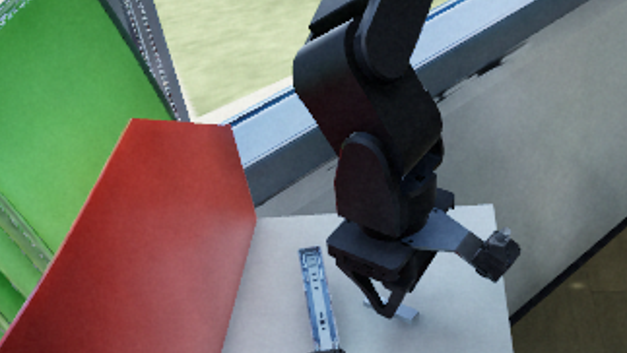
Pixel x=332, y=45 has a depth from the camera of 19.9 in.
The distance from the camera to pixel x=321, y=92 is 20.6 in.
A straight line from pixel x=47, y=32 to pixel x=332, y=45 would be 9.1 in long.
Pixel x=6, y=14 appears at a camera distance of 22.5 in.
